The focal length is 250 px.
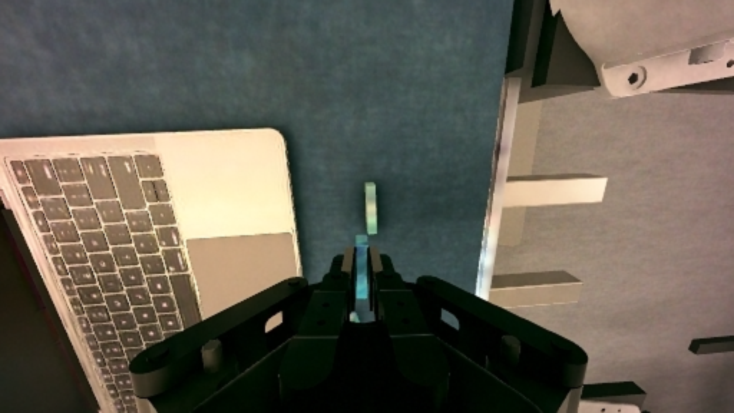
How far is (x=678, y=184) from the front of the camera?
1078 mm

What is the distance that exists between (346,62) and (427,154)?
0.096m

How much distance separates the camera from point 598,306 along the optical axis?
1.226 meters

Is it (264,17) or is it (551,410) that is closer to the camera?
(551,410)

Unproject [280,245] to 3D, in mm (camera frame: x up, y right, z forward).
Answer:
(-33, -74, 211)

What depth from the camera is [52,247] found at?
0.642ft

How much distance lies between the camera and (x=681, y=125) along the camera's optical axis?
1.007 m

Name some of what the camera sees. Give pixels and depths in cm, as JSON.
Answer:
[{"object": "mottled pale block", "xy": [369, 212], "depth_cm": 20.6}]

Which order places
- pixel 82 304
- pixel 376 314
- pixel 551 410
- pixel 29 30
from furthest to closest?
pixel 82 304, pixel 29 30, pixel 376 314, pixel 551 410

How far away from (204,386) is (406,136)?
7.53 inches

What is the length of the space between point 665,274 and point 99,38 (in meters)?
1.987

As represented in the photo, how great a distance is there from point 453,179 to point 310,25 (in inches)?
6.48

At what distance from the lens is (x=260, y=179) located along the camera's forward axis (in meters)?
0.194

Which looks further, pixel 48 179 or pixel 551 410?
pixel 48 179

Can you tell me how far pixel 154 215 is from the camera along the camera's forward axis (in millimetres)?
195

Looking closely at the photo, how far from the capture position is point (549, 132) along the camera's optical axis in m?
0.971

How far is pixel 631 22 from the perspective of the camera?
155 mm

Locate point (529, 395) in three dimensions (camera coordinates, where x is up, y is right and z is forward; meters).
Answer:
(-0.050, 0.043, 0.065)
